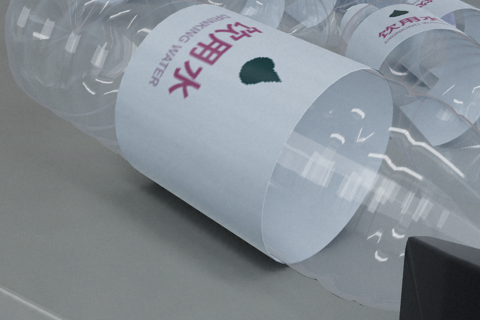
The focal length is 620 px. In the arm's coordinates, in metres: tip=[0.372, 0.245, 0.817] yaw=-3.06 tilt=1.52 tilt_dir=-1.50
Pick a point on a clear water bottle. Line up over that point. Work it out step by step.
Clear water bottle: at (207, 116)
Spot straight below the gripper: below the picture
Error right in the picture ≈ -0.006 m
Error up in the picture ≈ 0.092 m
Picture right, in the arm's axes = (cos(yaw), sin(yaw)) = (cos(-3.06), sin(-3.06)) = (-0.997, -0.082)
Picture up, in the arm's axes = (-sin(yaw), cos(yaw)) = (0.082, -0.997)
Move = error right × picture right + error up × picture up = -0.006 × (-0.997, -0.082) + 0.092 × (0.082, -0.997) = (0.014, -0.091) m
Target = tip + move = (0.372, 0.245) + (0.014, -0.091) = (0.386, 0.154) m
Length of the move = √(0.014² + (-0.091)²) = 0.092 m
Lined up before the move (within 0.02 m)? 0.092 ≥ 0.02, so no
